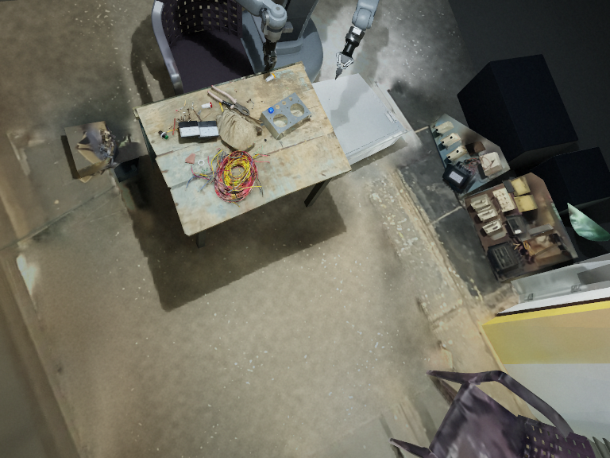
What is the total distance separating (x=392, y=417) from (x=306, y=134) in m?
1.714

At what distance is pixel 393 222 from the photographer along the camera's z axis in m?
3.213

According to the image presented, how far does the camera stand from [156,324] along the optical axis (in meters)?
2.731

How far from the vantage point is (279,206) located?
307.1 cm

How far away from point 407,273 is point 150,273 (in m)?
1.583

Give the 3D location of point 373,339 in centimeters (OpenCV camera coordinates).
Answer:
(41.8, 67.0, 297.7)

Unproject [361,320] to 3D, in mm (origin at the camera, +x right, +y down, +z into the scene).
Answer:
(348, 557, 2992)

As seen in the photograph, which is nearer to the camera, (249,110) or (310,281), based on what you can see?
(249,110)

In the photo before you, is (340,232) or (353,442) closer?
(353,442)

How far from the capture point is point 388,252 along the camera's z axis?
314.7 cm

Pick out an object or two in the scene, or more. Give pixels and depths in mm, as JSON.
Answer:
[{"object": "ammeter", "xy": [190, 132], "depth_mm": 2241}, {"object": "pink handled pliers", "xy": [237, 105], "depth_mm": 2374}]

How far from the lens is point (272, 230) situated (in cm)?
302.1

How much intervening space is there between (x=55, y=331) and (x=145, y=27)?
1.974 m

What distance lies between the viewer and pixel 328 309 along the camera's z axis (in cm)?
296.4

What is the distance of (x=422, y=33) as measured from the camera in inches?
144.80

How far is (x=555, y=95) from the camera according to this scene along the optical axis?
3.242m

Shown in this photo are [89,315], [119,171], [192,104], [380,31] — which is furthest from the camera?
[380,31]

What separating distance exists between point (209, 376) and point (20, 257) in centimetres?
122.2
